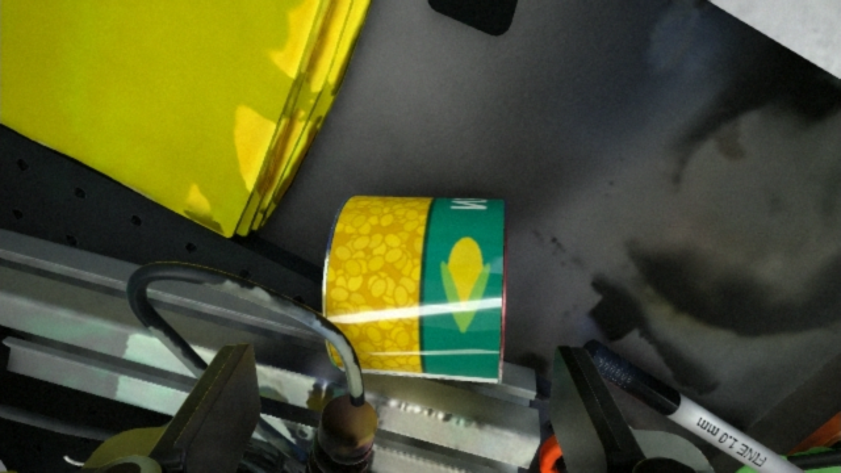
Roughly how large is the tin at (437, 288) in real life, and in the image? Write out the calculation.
Actual span ≈ 5.5 cm
Edges: (323, 284), (505, 291)
Apparent span = √((505 − 323)² + (291 − 284)²) = 182 px
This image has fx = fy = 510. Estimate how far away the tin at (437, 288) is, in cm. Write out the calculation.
Depth = focal length × actual span ÷ apparent span = 510 × 5.5 ÷ 182 = 15.4 cm
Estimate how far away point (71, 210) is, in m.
0.22
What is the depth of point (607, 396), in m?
0.10
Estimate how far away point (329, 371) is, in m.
0.19
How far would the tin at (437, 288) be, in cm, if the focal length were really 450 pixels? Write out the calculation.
Depth = focal length × actual span ÷ apparent span = 450 × 5.5 ÷ 182 = 13.6 cm
